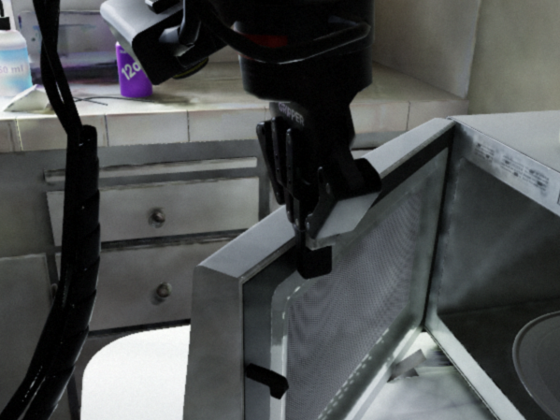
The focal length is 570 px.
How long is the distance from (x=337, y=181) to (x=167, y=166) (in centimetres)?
86.4

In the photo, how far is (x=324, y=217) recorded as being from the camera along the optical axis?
1.014ft

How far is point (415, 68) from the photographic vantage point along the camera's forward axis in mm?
1412

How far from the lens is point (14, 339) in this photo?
1.183 m

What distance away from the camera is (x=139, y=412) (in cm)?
65.3

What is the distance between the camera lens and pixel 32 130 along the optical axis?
1022mm

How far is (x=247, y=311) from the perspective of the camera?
13.62 inches

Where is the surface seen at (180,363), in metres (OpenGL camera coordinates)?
(-0.127, -0.197, -0.731)

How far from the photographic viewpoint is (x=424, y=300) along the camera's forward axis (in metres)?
0.741

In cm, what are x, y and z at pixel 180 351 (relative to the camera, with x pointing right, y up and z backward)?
(-13.1, -18.6, -75.3)

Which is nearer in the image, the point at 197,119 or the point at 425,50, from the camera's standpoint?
the point at 197,119

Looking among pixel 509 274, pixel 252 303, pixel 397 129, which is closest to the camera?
pixel 252 303

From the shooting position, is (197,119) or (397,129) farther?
(397,129)

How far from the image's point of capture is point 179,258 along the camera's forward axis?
1.204 m

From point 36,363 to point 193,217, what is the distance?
0.871m

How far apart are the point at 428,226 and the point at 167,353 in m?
0.371

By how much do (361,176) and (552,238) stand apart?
1.796 feet
